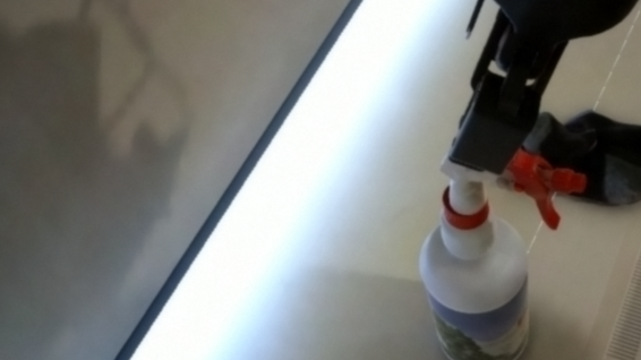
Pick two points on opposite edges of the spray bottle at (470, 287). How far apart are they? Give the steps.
Actual size ≈ 8.3 cm
Endpoints: (425, 288), (527, 286)
Size in the image = √((527 − 425)² + (288 − 286)²) = 102 px
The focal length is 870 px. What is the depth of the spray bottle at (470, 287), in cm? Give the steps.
Depth = focal length × actual size / size in the image = 870 × 8.3 / 102 = 70.8 cm
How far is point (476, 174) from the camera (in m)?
0.573
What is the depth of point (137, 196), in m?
0.770
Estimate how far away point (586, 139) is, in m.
0.861
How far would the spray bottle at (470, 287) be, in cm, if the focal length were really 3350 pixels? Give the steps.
Depth = focal length × actual size / size in the image = 3350 × 8.3 / 102 = 272.6 cm
